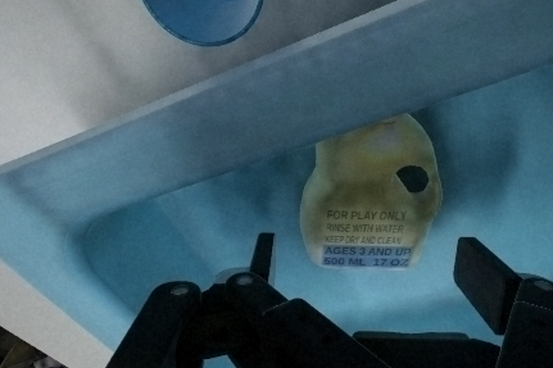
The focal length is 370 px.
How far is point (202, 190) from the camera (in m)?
0.184
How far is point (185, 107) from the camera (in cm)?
9.1
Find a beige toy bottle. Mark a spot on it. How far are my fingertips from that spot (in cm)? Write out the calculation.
Where the fingertips would meet: at (361, 244), depth ≈ 17.0 cm
Beige toy bottle: at (365, 196), depth ≈ 15.4 cm
Ahead = object depth − fingertip depth = 15.4 − 17.0 = -1.6 cm
Right of the fingertips ≈ -0.1 cm
Down from the fingertips ≈ -2.3 cm
Straight-line distance = √(ahead² + right² + down²) = √((-1.6)² + (-0.1)² + (-2.3)²) = 2.8 cm
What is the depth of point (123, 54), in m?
0.184
